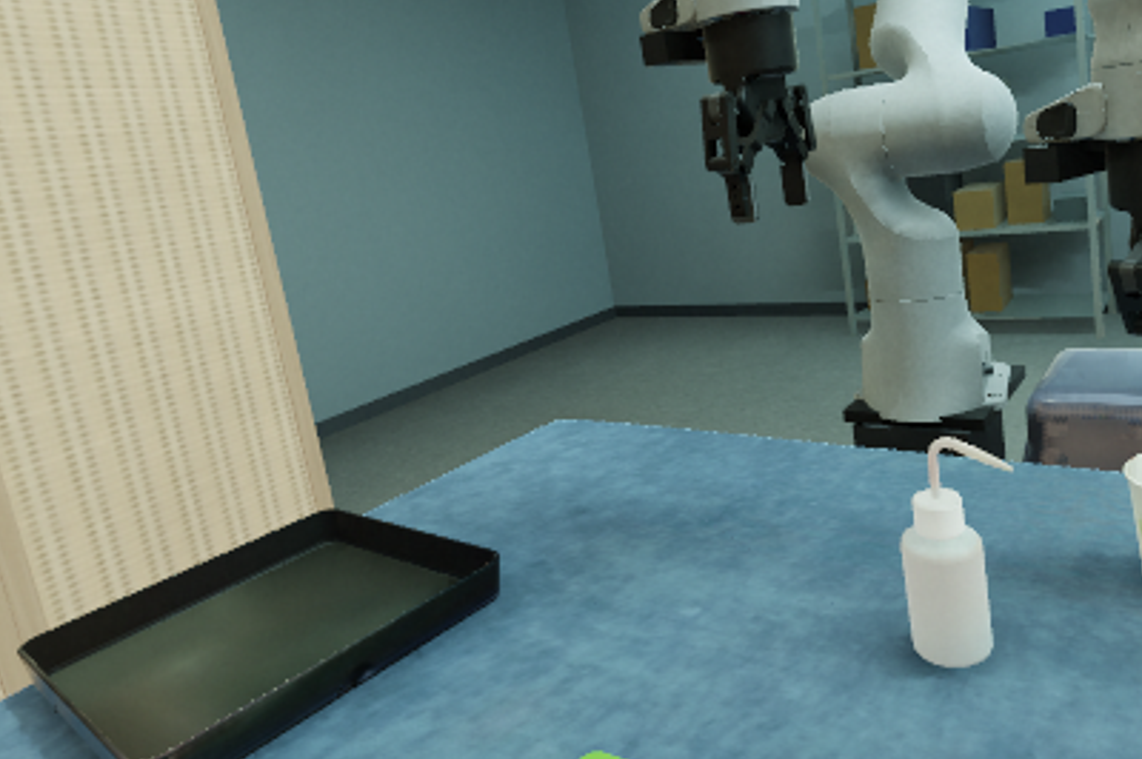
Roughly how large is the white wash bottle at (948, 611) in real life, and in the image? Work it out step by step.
Physical size: about 8.5 cm
Edges: (941, 542), (954, 667)
Size in pixels = sqrt((954 - 941)^2 + (667 - 542)^2) = 126 px
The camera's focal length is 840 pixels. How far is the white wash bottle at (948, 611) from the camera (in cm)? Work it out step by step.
Distance = focal length * physical size / size in pixels = 840 * 8.5 / 126 = 56.7 cm
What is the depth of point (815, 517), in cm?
79.3
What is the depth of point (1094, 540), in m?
0.683
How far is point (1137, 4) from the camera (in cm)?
51.5
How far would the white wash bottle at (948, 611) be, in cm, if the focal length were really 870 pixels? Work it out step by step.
Distance = focal length * physical size / size in pixels = 870 * 8.5 / 126 = 58.7 cm
